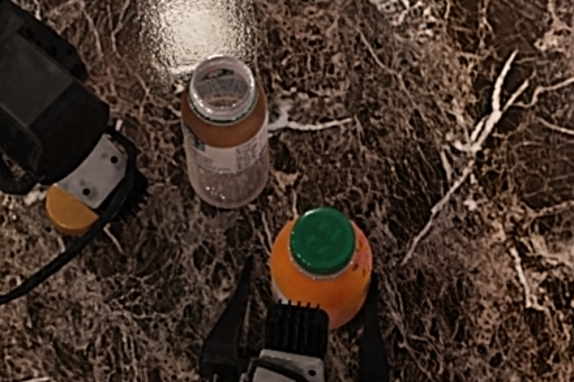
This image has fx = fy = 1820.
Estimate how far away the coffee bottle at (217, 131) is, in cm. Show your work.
Actual size: about 5.1 cm
Edges: (184, 135), (267, 127)
Size in the image = sqrt((267 - 184)^2 + (135 - 127)^2) = 83 px
Distance = focal length * actual size / size in the image = 1820 * 5.1 / 83 = 111.8 cm
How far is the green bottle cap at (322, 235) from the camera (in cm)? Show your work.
Actual size: about 4.1 cm
Edges: (322, 207), (322, 274)
Size in the image = 274 - 207 = 67 px
Distance = focal length * actual size / size in the image = 1820 * 4.1 / 67 = 111.4 cm
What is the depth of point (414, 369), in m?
1.198
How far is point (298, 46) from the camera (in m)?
1.250
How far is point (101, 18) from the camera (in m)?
1.251
